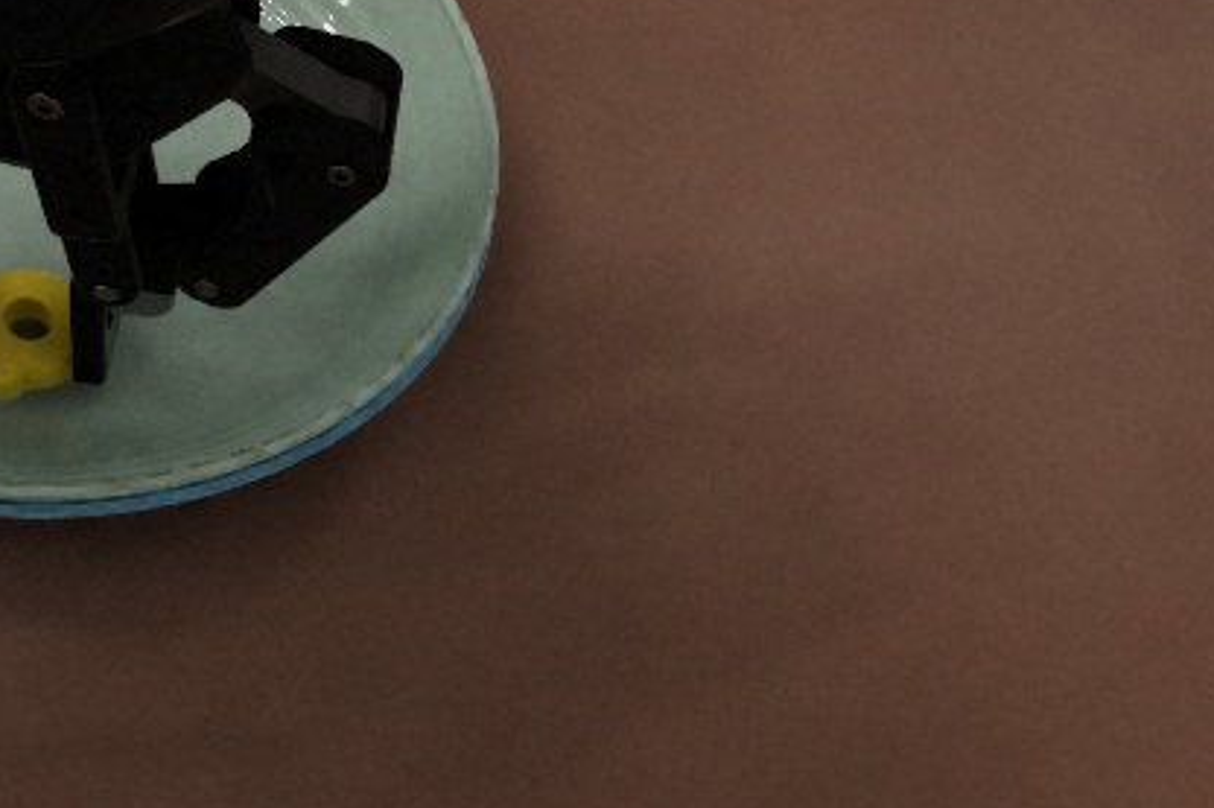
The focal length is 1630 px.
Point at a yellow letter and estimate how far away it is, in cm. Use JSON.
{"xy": [48, 366], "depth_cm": 34.1}
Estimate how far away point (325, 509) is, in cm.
37.4
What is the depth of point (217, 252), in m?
0.305
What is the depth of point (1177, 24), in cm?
55.5
